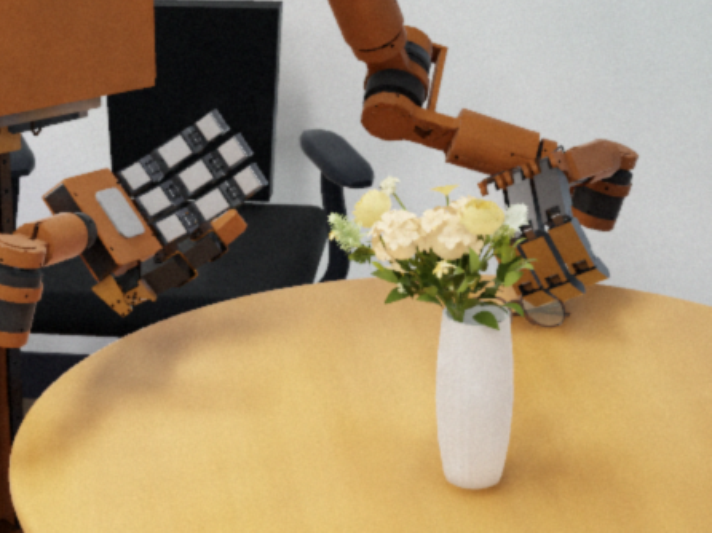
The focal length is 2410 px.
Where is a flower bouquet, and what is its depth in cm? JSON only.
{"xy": [466, 221], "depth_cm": 239.2}
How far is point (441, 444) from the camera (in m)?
2.509
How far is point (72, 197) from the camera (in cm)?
266.8
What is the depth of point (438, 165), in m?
4.273
